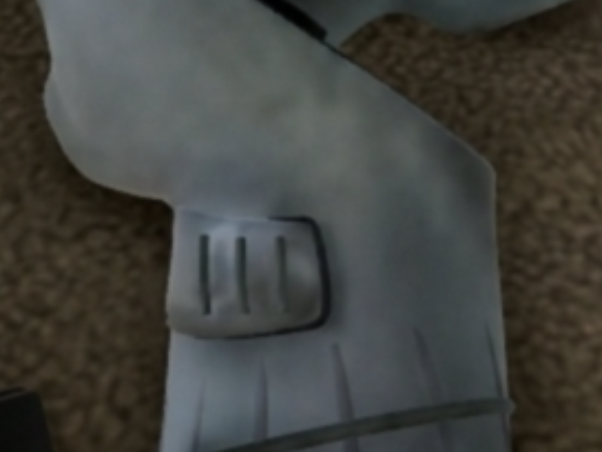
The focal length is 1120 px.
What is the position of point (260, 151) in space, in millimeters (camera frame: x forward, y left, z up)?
(128, 5, 8)

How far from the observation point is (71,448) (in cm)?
15.1

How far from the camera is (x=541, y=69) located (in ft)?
0.590

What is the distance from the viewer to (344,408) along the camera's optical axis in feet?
0.373

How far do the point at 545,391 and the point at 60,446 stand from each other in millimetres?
64

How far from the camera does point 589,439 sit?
145mm

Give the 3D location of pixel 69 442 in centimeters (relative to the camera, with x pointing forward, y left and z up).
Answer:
(15.1, 3.0, -2.8)

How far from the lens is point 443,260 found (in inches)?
4.81

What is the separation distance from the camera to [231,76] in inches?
4.97

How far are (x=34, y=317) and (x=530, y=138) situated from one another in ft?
0.256

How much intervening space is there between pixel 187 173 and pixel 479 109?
0.058m

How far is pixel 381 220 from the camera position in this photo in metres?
0.122

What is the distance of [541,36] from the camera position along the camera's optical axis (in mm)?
185

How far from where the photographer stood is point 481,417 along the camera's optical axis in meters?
0.117

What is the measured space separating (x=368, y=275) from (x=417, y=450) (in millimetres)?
19

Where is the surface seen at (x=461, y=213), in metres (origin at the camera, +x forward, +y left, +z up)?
(0.126, -0.018, 0.001)
